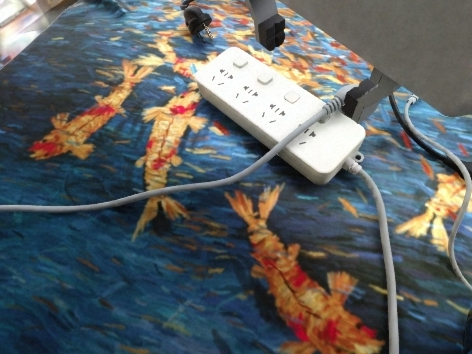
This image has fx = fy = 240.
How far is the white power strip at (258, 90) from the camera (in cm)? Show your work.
True span: about 7.6 cm
Edges: (234, 121), (274, 71)
Span in pixels = sqrt((274 - 234)^2 + (121 - 71)^2) = 64 px
Depth = focal length * true span / span in pixels = 240 * 7.6 / 64 = 28.5 cm
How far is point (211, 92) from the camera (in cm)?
27.5
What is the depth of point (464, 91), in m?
0.081
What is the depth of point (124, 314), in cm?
21.7
